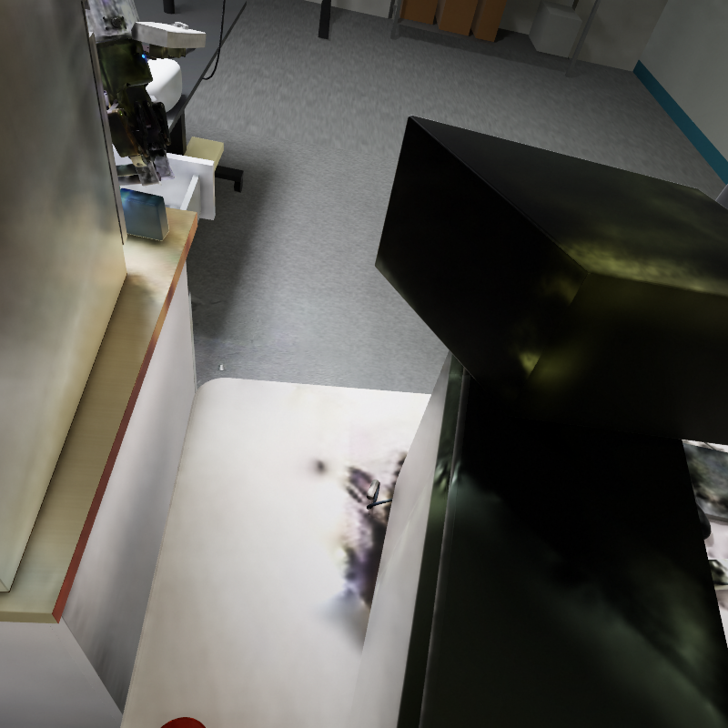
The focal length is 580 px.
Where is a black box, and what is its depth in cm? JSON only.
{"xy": [540, 318], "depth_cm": 45.0}
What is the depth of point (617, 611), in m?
0.418
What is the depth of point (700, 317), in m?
0.429
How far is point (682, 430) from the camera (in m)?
0.535
